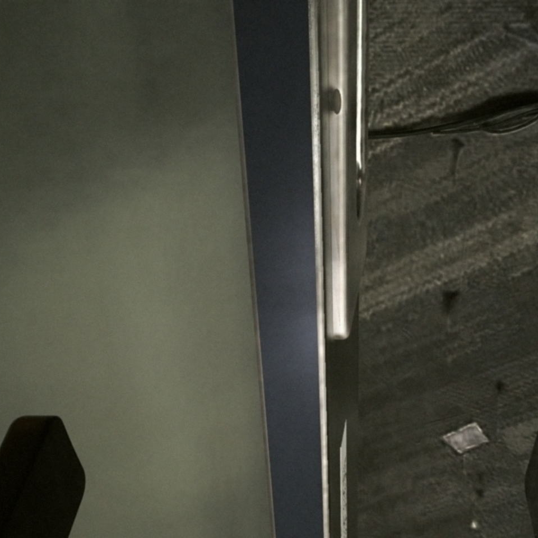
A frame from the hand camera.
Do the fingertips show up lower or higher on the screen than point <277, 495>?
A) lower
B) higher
B
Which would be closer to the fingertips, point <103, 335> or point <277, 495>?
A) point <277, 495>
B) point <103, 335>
A
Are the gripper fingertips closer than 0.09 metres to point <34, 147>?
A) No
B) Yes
A
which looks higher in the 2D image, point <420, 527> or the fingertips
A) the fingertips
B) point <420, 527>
A
